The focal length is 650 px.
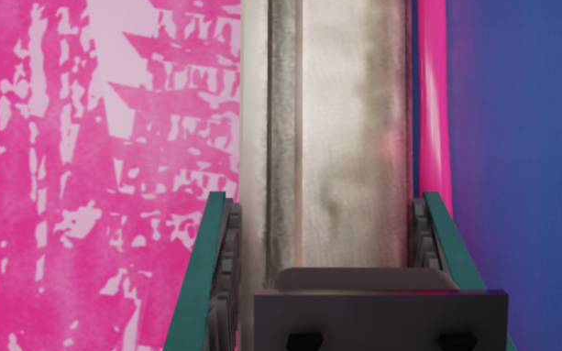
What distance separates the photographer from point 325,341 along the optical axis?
6.9 cm

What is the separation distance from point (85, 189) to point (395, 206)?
237 mm

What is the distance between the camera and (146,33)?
0.365 metres

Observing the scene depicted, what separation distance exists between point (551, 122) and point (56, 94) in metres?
0.269

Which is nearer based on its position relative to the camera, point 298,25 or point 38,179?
point 298,25

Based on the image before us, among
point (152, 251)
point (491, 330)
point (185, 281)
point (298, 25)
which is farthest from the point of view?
point (152, 251)

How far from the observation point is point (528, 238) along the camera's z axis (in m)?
0.185

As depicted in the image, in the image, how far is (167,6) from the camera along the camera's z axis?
14.42 inches

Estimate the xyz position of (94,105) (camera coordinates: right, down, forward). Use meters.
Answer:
(-0.103, -0.038, 0.362)

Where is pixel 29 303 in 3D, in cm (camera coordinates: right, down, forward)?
(-13.5, 6.9, 35.2)

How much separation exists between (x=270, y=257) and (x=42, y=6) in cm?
26.5

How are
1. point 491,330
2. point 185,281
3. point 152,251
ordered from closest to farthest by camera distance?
point 491,330 → point 185,281 → point 152,251

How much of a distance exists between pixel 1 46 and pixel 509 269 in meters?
0.302

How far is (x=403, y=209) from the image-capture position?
6.40 inches

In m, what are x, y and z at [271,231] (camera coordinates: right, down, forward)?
(-0.002, 0.014, 0.169)

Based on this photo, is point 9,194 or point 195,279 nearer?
point 195,279

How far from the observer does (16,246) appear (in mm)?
355

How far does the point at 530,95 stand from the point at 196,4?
0.741ft

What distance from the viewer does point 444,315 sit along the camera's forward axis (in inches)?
2.72

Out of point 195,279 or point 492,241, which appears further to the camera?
point 492,241

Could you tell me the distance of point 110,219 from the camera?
14.00 inches

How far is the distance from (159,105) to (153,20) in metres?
0.048

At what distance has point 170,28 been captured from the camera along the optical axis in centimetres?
36.5
